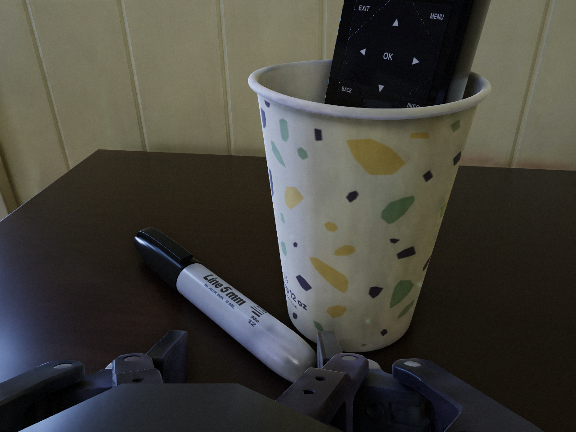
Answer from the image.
estimated 3D distance, the speckled white paper cup seen at column 346, row 254 to the white marker seen at column 211, row 302:
2.9 inches
farther of point column 83, row 222 and the speckled white paper cup seen at column 346, row 254:
Point column 83, row 222
point column 83, row 256 camera distance:
10.7 inches
